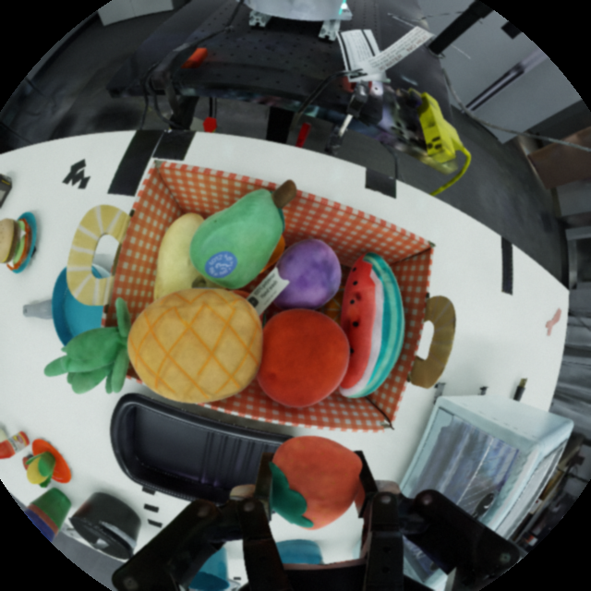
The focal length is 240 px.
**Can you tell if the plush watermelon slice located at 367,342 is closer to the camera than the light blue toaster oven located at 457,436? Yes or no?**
yes

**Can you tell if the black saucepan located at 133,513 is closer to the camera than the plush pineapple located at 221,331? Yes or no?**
no

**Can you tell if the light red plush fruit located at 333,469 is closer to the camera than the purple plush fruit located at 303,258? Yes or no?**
yes

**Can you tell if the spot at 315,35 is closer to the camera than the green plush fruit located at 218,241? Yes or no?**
no

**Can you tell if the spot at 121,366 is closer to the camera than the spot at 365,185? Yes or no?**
yes

